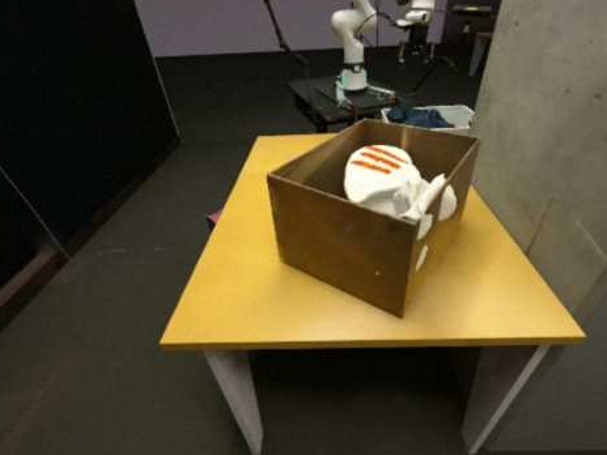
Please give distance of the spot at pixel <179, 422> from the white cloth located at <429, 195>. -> Around 1315 millimetres.
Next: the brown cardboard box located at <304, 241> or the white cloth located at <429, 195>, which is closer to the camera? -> The white cloth.
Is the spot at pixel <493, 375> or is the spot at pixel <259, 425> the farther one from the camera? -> The spot at pixel <259, 425>.
